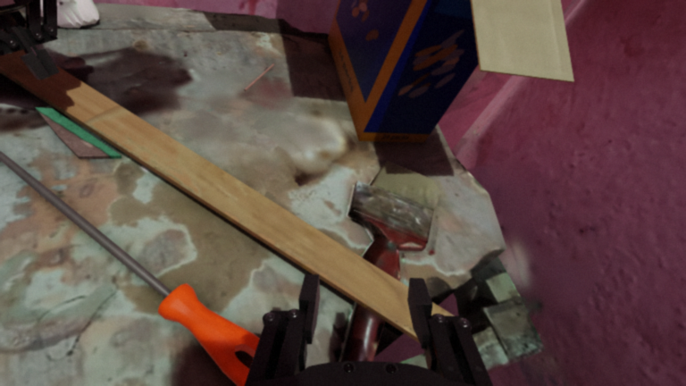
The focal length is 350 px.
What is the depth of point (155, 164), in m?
0.315
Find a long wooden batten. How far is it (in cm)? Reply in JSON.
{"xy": [255, 218], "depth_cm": 31.0}
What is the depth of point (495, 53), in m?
0.249
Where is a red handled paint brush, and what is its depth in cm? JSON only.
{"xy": [401, 228], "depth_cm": 35.7}
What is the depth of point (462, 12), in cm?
31.8
